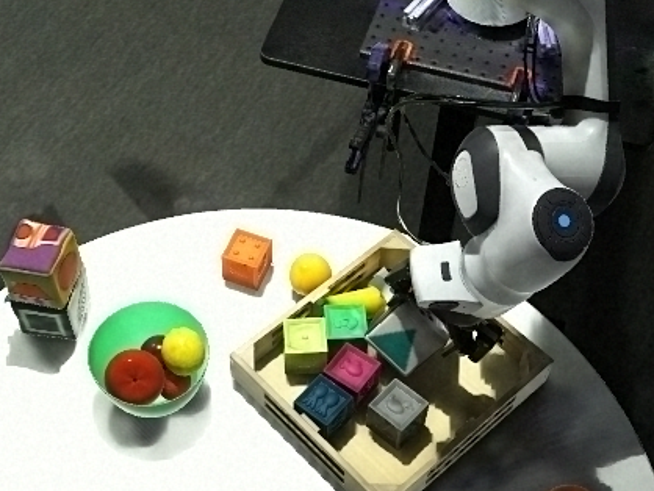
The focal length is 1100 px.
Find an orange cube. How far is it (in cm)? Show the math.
Location: (247, 265)
Edges: (238, 284), (254, 234)
Size in pixels = √((254 - 238)² + (284 - 234)²) = 52 px
Real size ≈ 7.4 cm
Distance = focal length · real size / size in pixels = 1100 · 7.4 / 52 = 156.5 cm
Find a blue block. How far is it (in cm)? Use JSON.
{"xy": [327, 408], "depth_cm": 134.7}
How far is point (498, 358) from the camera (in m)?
1.443
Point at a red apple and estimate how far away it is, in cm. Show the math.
Location: (122, 383)
Edges: (108, 363), (162, 390)
Size in pixels = √((162 - 108)² + (390 - 363)²) = 60 px
Real size ≈ 7.4 cm
Distance = focal length · real size / size in pixels = 1100 · 7.4 / 60 = 135.7 cm
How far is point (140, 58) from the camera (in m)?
2.817
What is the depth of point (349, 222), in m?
1.575
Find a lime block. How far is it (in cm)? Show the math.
Location: (309, 360)
Edges: (305, 318), (305, 373)
Size in pixels = 373 - 318 = 55 px
Real size ≈ 7.2 cm
Distance = focal length · real size / size in pixels = 1100 · 7.2 / 55 = 144.0 cm
